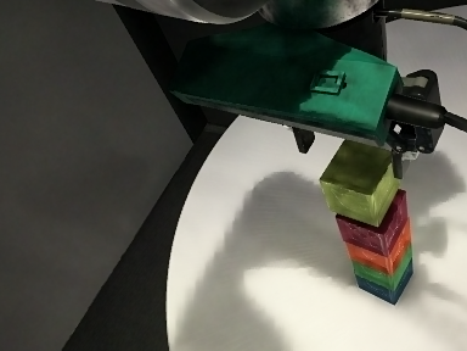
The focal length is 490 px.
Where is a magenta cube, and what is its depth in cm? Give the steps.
Location: (366, 240)
Endpoints: (345, 242), (408, 217)
Span in pixels = √((408 − 345)² + (242 − 217)²) = 68 px
Physical span ≈ 7.2 cm
Distance from the camera = focal length × physical span / span in pixels = 490 × 7.2 / 68 = 51.9 cm
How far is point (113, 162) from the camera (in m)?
1.611
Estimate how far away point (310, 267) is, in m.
0.701
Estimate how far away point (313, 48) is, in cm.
26.7
